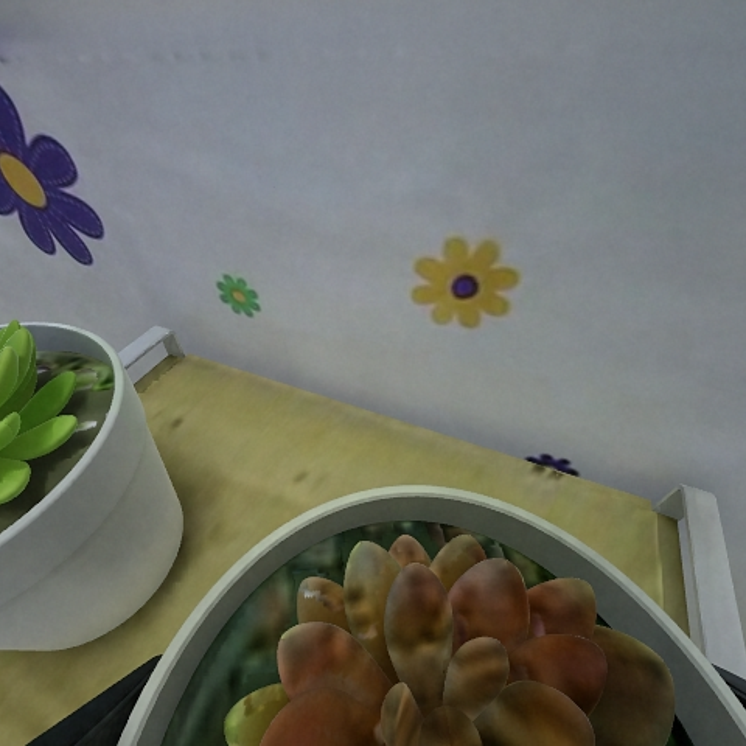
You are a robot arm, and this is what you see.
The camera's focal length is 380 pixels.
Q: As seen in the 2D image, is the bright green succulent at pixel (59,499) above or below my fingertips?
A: In the 2D image, the bright green succulent at pixel (59,499) is above the fingertips.
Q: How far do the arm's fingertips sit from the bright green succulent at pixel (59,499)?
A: I estimate 88 millimeters.
